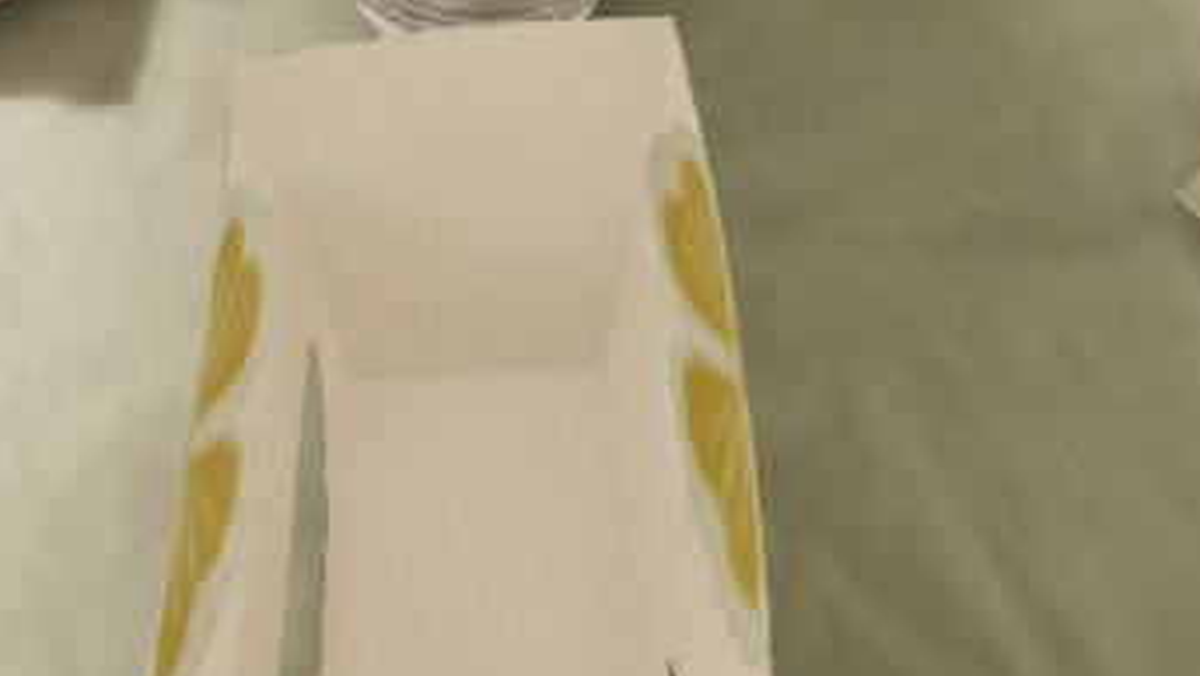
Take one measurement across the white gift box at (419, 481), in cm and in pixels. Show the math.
Real size ~ 4.8 cm
Edges: (181, 481), (754, 481)
Size in pixels = 754 - 181 = 573 px
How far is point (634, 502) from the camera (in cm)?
17.2
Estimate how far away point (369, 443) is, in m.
0.206
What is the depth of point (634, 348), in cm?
16.8
